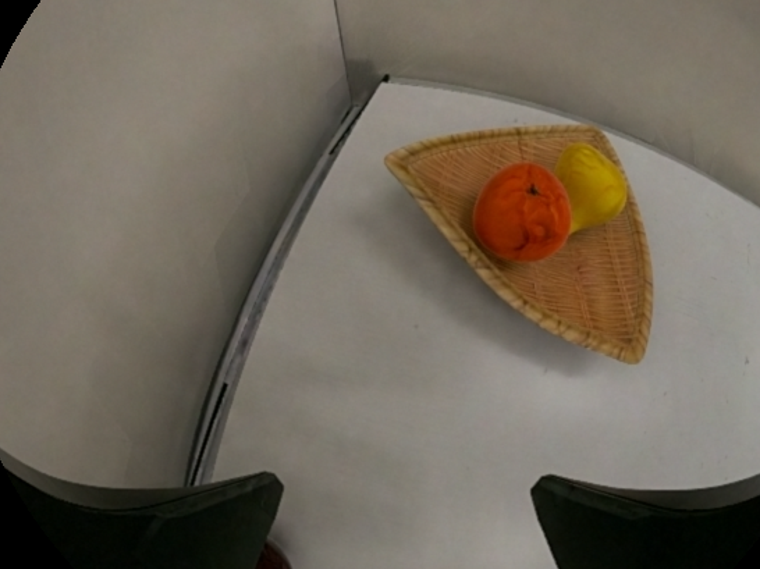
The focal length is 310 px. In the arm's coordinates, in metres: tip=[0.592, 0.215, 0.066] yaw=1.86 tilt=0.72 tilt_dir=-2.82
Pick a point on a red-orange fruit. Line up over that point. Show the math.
Red-orange fruit: pixel (529, 226)
Spot straight below the gripper: (410, 439)
Offset right in the picture ≈ 0.070 m
Offset up in the picture ≈ 0.119 m
Picture right, in the arm's axes = (cos(yaw), sin(yaw)) = (cos(1.86), sin(1.86)) = (-0.285, 0.958)
Picture up, in the arm's axes = (-sin(yaw), cos(yaw)) = (-0.958, -0.285)
Move = offset right × picture right + offset up × picture up = 0.070 × (-0.285, 0.958) + 0.119 × (-0.958, -0.285) = (-0.134, 0.033) m
Target = tip + move = (0.592, 0.215) + (-0.134, 0.033) = (0.458, 0.248) m
Distance to move = √((-0.134)² + 0.033²) = 0.138 m
Lined up before moving (within 0.02 m)? 0.138 ≥ 0.02, so no
